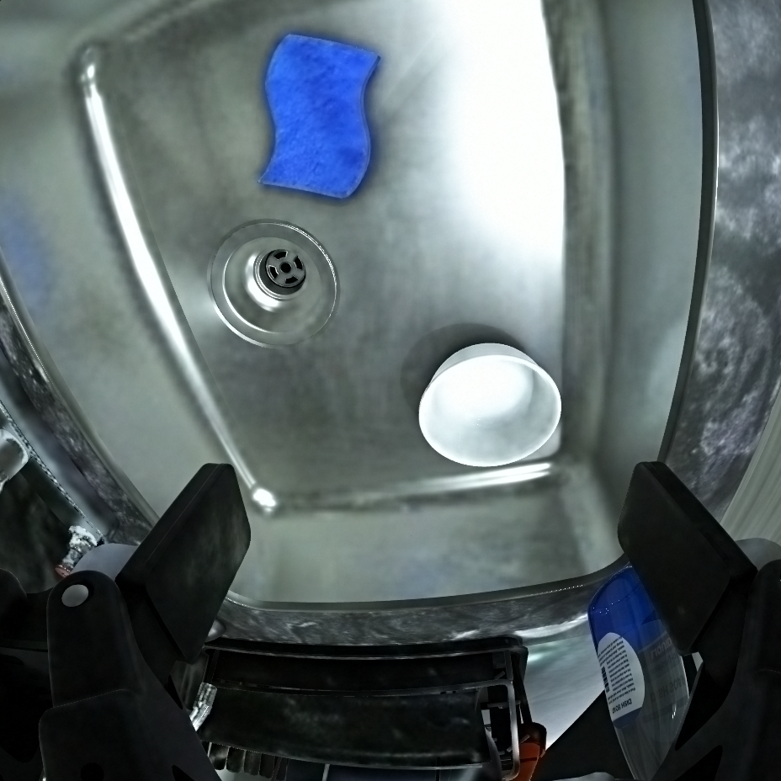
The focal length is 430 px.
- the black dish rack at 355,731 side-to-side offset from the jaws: Left: 7 centimetres
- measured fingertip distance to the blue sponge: 26 centimetres
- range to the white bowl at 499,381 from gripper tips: 29 centimetres
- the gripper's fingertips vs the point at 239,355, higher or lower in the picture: Lower
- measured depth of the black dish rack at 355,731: 34 centimetres
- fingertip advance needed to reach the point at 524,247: 25 centimetres
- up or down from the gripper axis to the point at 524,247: Up
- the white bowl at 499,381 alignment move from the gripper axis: Right: 7 centimetres, down: 8 centimetres
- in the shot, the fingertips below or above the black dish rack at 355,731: Above
